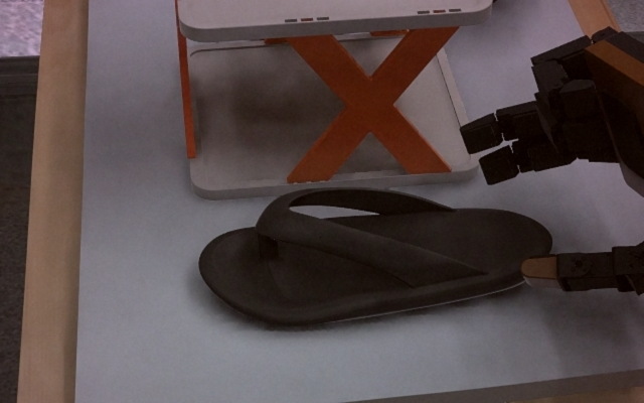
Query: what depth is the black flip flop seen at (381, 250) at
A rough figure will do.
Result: About 4 feet.
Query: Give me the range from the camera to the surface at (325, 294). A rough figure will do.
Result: Looks like 4 feet.
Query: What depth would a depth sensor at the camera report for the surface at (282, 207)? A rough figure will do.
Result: The surface at (282, 207) sits about 4 feet away.
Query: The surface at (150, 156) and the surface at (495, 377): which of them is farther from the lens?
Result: The surface at (150, 156), it's more distant.
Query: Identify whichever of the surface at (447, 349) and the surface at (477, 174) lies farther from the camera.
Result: The surface at (477, 174) is the more distant one.
